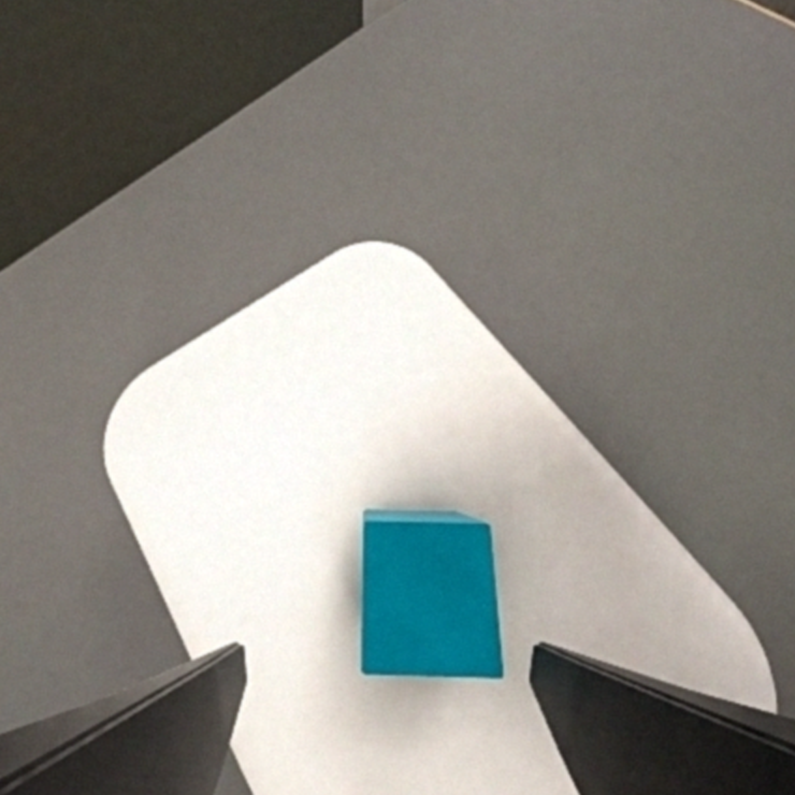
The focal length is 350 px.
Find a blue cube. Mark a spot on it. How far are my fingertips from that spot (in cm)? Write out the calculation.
Where the fingertips would meet: pixel (388, 658), depth ~ 8.3 cm
Blue cube: pixel (403, 550), depth ~ 10.7 cm
Ahead = object depth - fingertip depth = 10.7 - 8.3 = 2.4 cm
Right of the fingertips ~ 0.6 cm
Down from the fingertips ~ -1.3 cm
Total distance = sqrt(ahead**2 + right**2 + down**2) = sqrt(2.4**2 + 0.6**2 + (-1.3)**2) = 2.8 cm
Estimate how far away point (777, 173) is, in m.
0.308
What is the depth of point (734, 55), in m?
0.352
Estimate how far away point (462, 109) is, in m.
0.339
